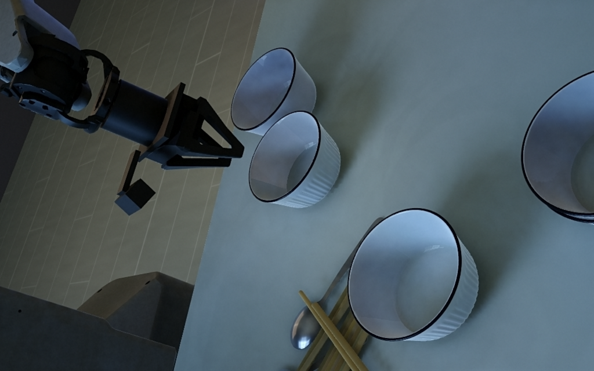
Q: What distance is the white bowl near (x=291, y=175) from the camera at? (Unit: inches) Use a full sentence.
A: Along the camera's viewing axis, the white bowl near (x=291, y=175) is 30.1 inches out.
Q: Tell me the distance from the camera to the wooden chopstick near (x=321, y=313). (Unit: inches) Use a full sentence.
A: The wooden chopstick near (x=321, y=313) has a depth from the camera of 24.5 inches.
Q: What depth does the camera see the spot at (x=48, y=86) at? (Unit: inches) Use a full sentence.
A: The distance between the lens and the spot at (x=48, y=86) is 24.5 inches.
